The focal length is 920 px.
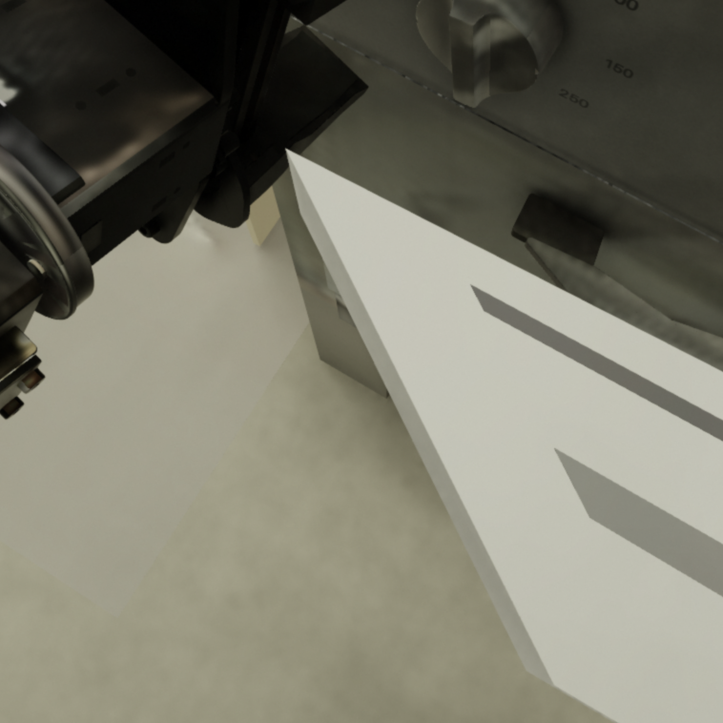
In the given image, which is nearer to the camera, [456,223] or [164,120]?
[164,120]

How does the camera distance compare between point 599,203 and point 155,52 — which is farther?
point 599,203

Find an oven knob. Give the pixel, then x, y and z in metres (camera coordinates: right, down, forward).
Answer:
(509, 9), at (0.038, -0.089, 0.229)

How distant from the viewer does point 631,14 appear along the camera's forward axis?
0.734ft

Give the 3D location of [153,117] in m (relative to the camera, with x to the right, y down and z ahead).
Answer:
(-0.038, -0.045, 0.168)

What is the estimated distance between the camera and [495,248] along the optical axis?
39.8cm

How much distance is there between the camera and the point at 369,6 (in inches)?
11.25

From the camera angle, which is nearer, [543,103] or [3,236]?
[3,236]

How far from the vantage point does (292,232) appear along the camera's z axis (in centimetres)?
55.1

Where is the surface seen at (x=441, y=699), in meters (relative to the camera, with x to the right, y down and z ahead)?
(0.068, 0.285, 0.791)

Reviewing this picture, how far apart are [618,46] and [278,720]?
0.687m

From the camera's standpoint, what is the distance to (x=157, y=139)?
0.548 ft

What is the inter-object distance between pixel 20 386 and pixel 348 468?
2.231ft

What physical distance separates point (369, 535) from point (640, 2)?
0.655 meters

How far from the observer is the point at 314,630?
2.648ft

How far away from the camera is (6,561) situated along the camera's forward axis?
0.828 m

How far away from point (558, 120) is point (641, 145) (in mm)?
28

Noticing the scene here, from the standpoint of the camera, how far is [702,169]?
0.869ft
